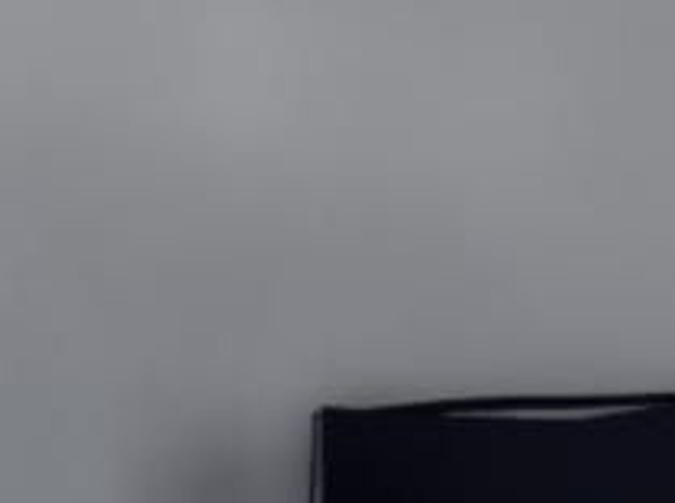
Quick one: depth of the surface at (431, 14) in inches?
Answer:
5.4 in.
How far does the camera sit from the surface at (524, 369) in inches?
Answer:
5.6 in.
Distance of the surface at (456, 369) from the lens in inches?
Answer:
5.6 in.
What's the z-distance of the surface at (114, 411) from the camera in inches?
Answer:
5.8 in.
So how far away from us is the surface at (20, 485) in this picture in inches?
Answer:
5.9 in.
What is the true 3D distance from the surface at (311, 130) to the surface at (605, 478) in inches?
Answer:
3.5 in.
